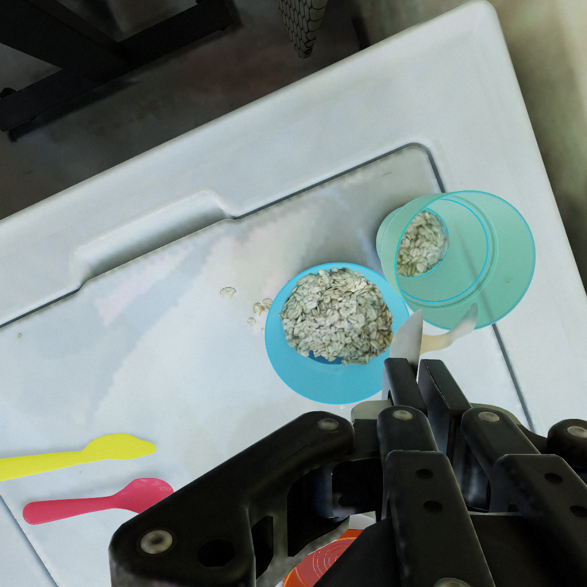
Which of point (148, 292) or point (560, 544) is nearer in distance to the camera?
point (560, 544)

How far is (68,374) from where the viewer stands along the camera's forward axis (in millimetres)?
482

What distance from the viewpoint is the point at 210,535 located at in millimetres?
83

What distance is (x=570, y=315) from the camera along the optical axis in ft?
1.514

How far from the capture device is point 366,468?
4.55 inches

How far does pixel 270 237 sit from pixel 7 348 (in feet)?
0.870

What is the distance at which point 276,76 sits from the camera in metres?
1.287

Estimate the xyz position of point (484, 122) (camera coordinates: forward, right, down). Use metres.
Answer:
(0.428, 0.159, -0.142)

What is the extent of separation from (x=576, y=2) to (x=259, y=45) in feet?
3.257

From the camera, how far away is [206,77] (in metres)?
1.291

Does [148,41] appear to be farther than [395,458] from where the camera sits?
Yes

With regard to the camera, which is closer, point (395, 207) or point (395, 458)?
point (395, 458)

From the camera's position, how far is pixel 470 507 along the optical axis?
12.3 centimetres

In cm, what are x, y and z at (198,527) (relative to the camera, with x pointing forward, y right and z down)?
(8.4, -1.6, 3.8)

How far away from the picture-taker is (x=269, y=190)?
445mm

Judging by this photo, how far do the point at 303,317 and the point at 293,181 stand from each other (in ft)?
0.385

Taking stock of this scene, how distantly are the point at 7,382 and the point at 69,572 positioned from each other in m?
0.211
